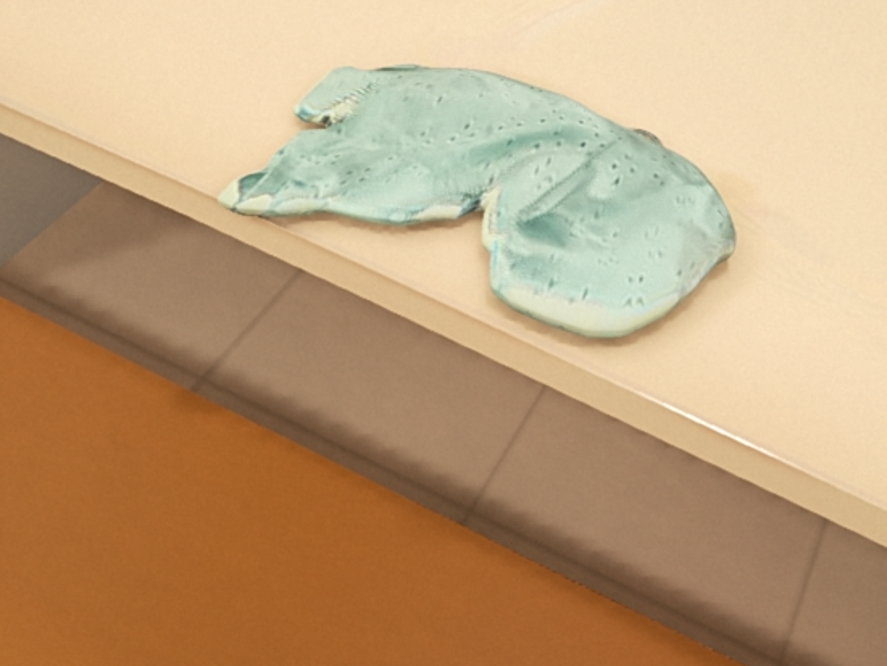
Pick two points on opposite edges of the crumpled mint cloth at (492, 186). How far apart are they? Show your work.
Physical span ≈ 38.2 cm
Opposite edges: (297, 117), (714, 266)
Span in the image = √((714 - 297)² + (266 - 117)²) = 443 px
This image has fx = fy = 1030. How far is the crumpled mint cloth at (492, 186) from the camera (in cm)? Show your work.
Distance from the camera = focal length · physical span / span in the image = 1030 · 38.2 / 443 = 88.8 cm
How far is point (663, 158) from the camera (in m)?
0.859
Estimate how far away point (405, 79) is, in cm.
91.9
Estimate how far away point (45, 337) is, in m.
1.005
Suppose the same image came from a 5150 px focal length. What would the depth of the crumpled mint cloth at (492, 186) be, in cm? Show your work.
Distance from the camera = focal length · physical span / span in the image = 5150 · 38.2 / 443 = 444.1 cm
